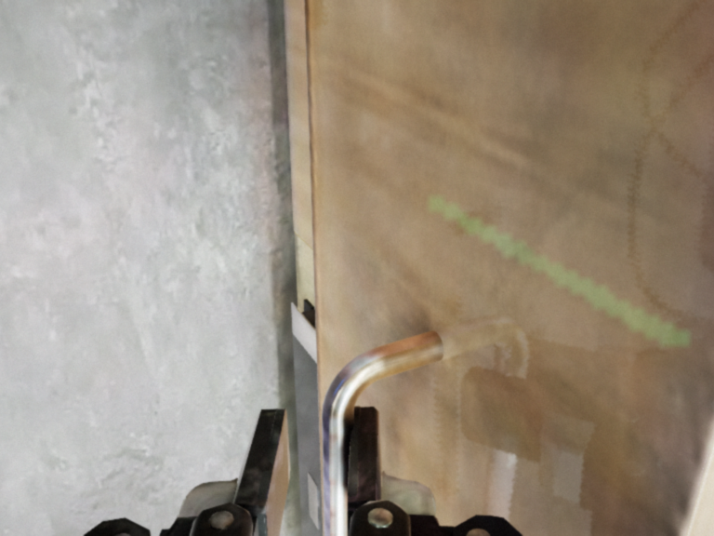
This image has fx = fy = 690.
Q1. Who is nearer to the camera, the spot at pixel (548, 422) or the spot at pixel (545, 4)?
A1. The spot at pixel (545, 4).

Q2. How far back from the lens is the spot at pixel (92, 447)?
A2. 1017 millimetres.

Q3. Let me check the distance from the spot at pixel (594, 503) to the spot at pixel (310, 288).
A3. 777 millimetres.

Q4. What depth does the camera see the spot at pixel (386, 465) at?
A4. 215 millimetres.

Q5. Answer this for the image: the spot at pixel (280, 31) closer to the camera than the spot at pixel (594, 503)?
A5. No.

